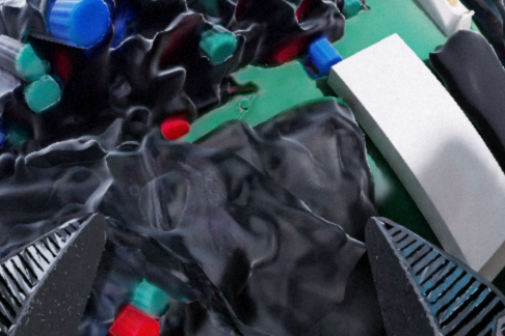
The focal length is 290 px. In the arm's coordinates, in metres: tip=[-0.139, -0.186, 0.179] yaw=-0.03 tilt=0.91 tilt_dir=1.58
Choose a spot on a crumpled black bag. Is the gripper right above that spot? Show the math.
Crumpled black bag: at (281, 238)
Spot straight below the gripper: (255, 216)
Gap right in the picture ≈ 0.021 m
Gap up in the picture ≈ -0.016 m
Picture right, in the arm's axes = (cos(yaw), sin(yaw)) = (cos(-0.03), sin(-0.03)) = (1.000, -0.030)
Picture up, in the arm's axes = (-sin(yaw), cos(yaw)) = (0.030, 1.000)
Move = gap right * picture right + gap up * picture up = 0.021 * (1.000, -0.030) + (-0.016) * (0.030, 1.000) = (0.021, -0.017) m
New position = tip + move = (-0.139, -0.186) + (0.021, -0.017) = (-0.118, -0.203) m
Distance to move = sqrt(0.021^2 + (-0.017)^2) = 0.027 m
Lined up (within 0.02 m)? 0.027 >= 0.02, so no
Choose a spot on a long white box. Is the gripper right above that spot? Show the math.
Long white box: at (402, 105)
Spot straight below the gripper: (255, 216)
Gap right in the picture ≈ 0.176 m
Gap up in the picture ≈ 0.136 m
Picture right, in the arm's axes = (cos(yaw), sin(yaw)) = (cos(-0.03), sin(-0.03)) = (1.000, -0.030)
Picture up, in the arm's axes = (-sin(yaw), cos(yaw)) = (0.030, 1.000)
Move = gap right * picture right + gap up * picture up = 0.176 * (1.000, -0.030) + 0.136 * (0.030, 1.000) = (0.180, 0.131) m
New position = tip + move = (-0.139, -0.186) + (0.180, 0.131) = (0.041, -0.055) m
Distance to move = sqrt(0.180^2 + 0.131^2) = 0.223 m
Lined up (within 0.02 m)? 0.223 >= 0.02, so no
